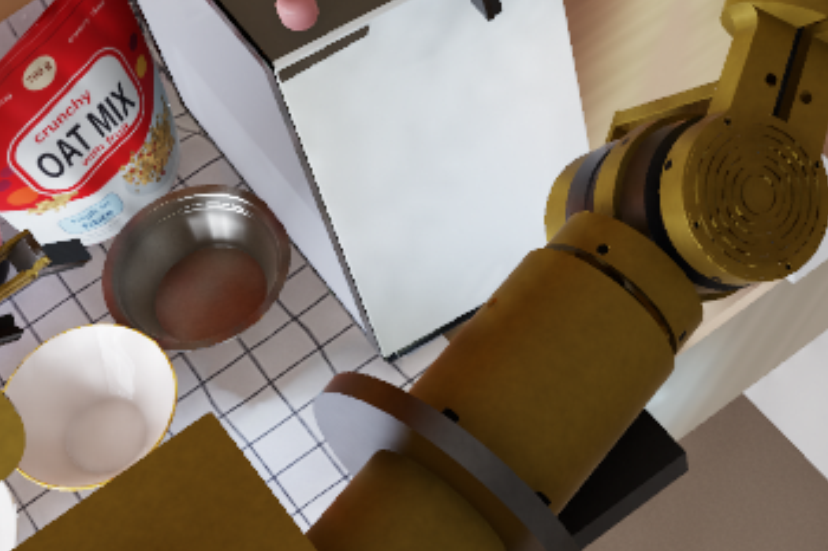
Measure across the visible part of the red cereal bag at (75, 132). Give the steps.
Physical span: about 19.6 cm
Opposite edges: (1, 214), (150, 52)
Apparent span = sqrt((150 - 1)^2 + (214 - 52)^2) = 220 px
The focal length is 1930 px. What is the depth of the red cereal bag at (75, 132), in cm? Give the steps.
Depth = focal length * physical span / apparent span = 1930 * 19.6 / 220 = 171.9 cm
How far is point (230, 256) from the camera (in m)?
1.736
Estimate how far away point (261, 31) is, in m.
1.319
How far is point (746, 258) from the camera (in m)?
1.017
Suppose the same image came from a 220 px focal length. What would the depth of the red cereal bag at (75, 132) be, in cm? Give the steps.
Depth = focal length * physical span / apparent span = 220 * 19.6 / 220 = 19.6 cm
